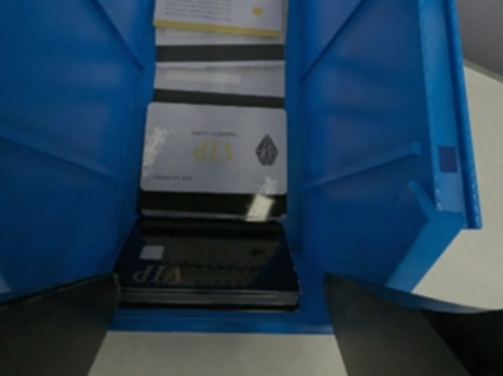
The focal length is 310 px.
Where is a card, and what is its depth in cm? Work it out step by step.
Location: (243, 163)
Edge pixels: (144, 145), (286, 153)
Span in pixels = sqrt((286 - 144)^2 + (153 - 145)^2) = 142 px
Physical span: about 8.6 cm
Depth = focal length * physical span / span in pixels = 310 * 8.6 / 142 = 18.8 cm
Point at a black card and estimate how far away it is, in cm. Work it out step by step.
Location: (190, 240)
Edge pixels: (120, 253), (291, 256)
Span in pixels = sqrt((291 - 120)^2 + (256 - 253)^2) = 171 px
Physical span: about 8.6 cm
Depth = focal length * physical span / span in pixels = 310 * 8.6 / 171 = 15.6 cm
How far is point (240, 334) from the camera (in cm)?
17.9
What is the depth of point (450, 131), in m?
0.094
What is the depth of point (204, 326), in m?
0.128
